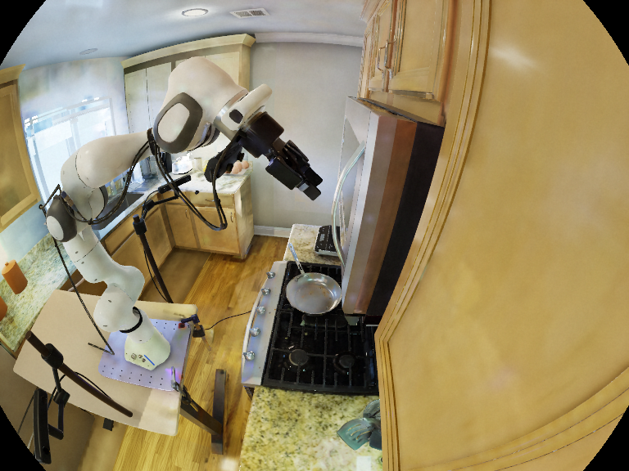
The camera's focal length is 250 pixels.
How far off is the cabinet door seen at <428, 62> from whoever took this picture? Tell me briefly. Depth: 30.7 cm.
How far from the camera would you say the utensil seen at <355, 444> is? Tell me briefly. About 48.5 cm from the camera.
Find the distance between the stove grate seen at <278, 383> and the camera. Tell me briefly. Estimated at 81.8 cm.
Given 90 cm, is the steel pan seen at <315, 296> nearer the camera than that? (yes/no) no
Looking at this photo, what's the depth of the microwave door seen at <348, 163>? Tell me briefly. It's about 42.5 cm away.
